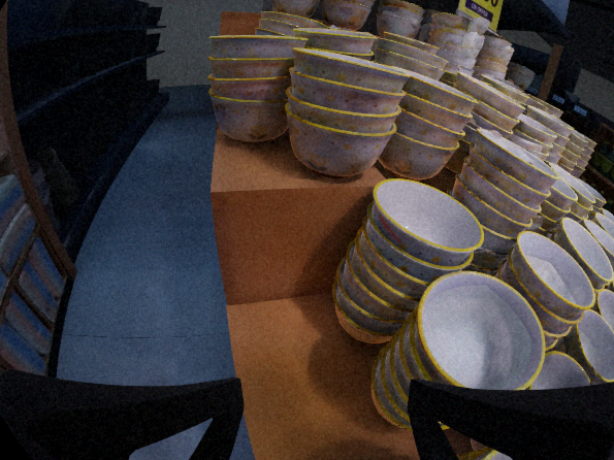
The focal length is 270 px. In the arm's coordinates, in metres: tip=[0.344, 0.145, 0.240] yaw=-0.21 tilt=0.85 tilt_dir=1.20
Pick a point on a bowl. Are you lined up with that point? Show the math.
Bowl: at (501, 202)
Where the gripper would land, going straight down: (291, 439)
Offset right in the picture ≈ 0.187 m
Offset up in the picture ≈ 0.178 m
Picture right, in the arm's axes = (cos(yaw), sin(yaw)) = (cos(-0.21), sin(-0.21)) = (0.978, -0.208)
Picture up, in the arm's axes = (-sin(yaw), cos(yaw)) = (0.208, 0.978)
Move = offset right × picture right + offset up × picture up = 0.187 × (0.978, -0.208) + 0.178 × (0.208, 0.978) = (0.220, 0.135) m
Target = tip + move = (0.344, 0.145) + (0.220, 0.135) = (0.564, 0.280) m
Length of the move = √(0.220² + 0.135²) = 0.258 m
Lined up (within 0.02 m)? 0.258 ≥ 0.02, so no
